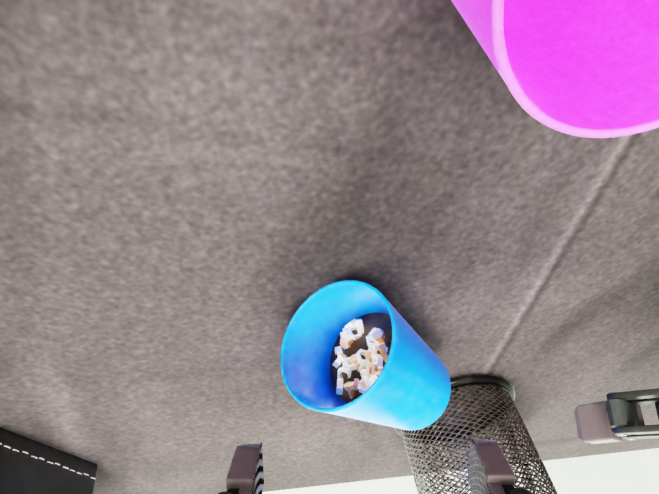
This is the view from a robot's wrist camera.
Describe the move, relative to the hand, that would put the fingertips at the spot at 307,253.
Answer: 23 mm left, 54 mm up, 66 mm forward
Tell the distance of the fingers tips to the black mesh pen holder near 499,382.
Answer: approximately 184 mm
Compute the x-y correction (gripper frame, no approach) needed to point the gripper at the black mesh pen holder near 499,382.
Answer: 99 mm right, 59 mm down
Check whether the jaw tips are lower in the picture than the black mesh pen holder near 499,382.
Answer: yes
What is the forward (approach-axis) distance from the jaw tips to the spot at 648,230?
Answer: approximately 98 mm
